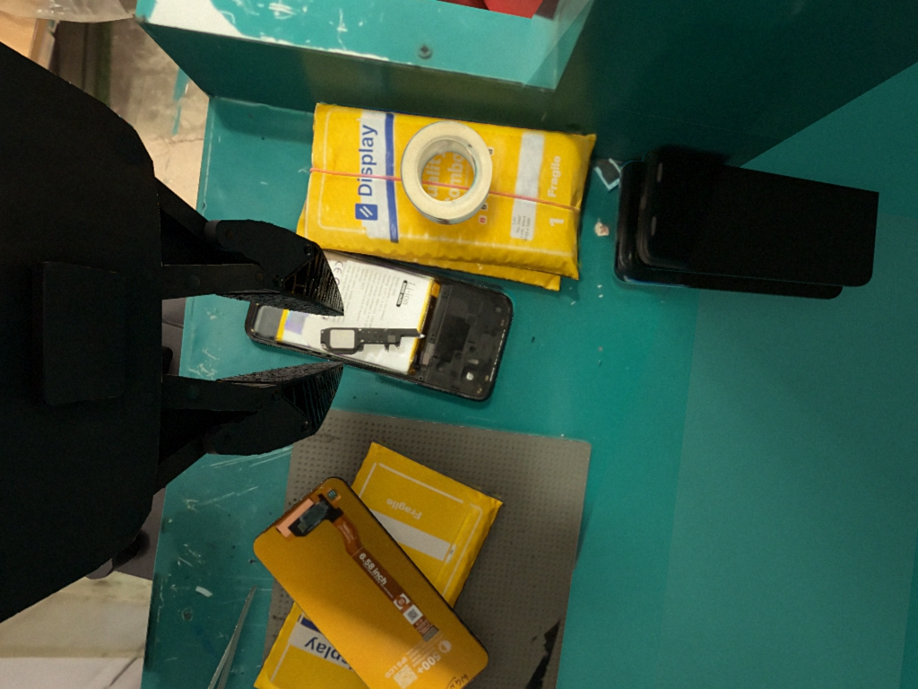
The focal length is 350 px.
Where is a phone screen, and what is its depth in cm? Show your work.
Position in the image: (405, 635)
Edge pixels: (327, 639), (415, 565)
Apparent size = √((415 - 327)² + (639 - 565)²) = 115 px
Physical size ≈ 7.1 cm
Depth = focal length · physical size / apparent size = 350 · 7.1 / 115 = 21.6 cm
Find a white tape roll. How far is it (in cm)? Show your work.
Position in the image: (449, 131)
Edge pixels: (399, 173), (492, 173)
Apparent size = 492 - 399 = 93 px
Physical size ≈ 4.9 cm
Depth = focal length · physical size / apparent size = 350 · 4.9 / 93 = 18.4 cm
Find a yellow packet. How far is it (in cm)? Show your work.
Position in the image: (437, 544)
Edge pixels: (361, 500), (477, 555)
Apparent size = √((477 - 361)² + (555 - 500)²) = 128 px
Physical size ≈ 8.4 cm
Depth = focal length · physical size / apparent size = 350 · 8.4 / 128 = 23.0 cm
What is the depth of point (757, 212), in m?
0.221
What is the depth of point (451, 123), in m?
0.183
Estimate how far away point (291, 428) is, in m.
0.136
